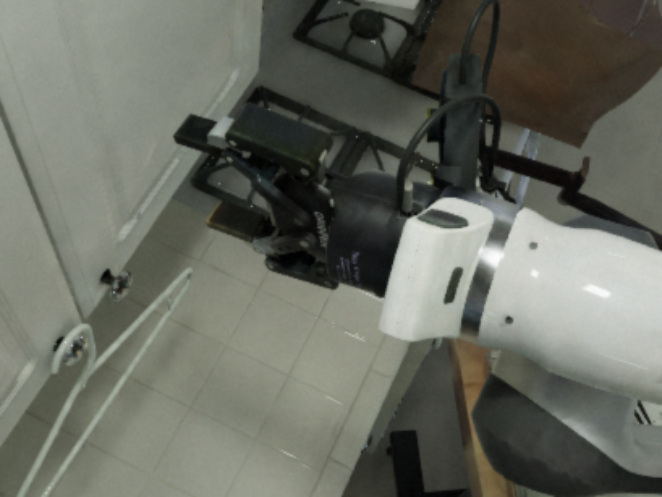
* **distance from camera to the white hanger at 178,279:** 101.1 cm
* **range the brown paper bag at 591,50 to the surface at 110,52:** 94.0 cm
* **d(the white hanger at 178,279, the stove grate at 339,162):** 56.5 cm
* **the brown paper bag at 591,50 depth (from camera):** 130.6 cm
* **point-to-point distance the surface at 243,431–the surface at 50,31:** 85.4 cm
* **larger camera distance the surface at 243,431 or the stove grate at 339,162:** the stove grate at 339,162
